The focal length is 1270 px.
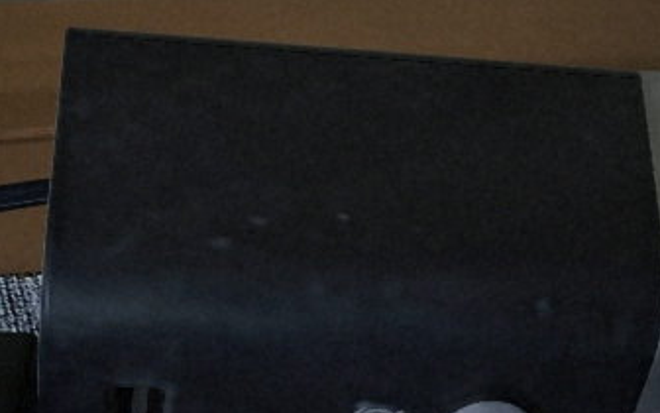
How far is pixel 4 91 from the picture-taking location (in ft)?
1.13

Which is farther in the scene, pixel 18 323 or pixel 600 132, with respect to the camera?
pixel 18 323

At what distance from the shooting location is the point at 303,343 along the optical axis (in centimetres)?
12.7

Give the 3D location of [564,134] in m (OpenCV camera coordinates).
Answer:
(0.028, -0.009, 0.157)

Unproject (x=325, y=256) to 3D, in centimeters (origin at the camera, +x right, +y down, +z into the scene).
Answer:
(-0.1, 0.5, 12.8)

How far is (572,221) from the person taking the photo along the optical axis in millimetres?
141

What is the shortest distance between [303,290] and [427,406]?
1.9 centimetres

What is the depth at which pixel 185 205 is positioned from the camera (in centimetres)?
13.2

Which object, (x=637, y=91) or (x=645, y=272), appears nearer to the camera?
(x=645, y=272)

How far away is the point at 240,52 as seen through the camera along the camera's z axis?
16.3cm

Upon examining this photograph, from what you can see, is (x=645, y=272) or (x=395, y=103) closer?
(x=645, y=272)

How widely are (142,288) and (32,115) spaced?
0.22m

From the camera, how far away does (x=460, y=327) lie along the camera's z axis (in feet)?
0.42

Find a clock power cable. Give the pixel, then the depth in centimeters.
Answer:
[2,201], 18.4 centimeters

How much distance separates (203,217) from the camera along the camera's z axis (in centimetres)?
13.0

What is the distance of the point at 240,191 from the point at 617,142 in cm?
4.9

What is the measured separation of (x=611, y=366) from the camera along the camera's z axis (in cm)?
13.3

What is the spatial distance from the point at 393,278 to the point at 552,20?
12.65 inches
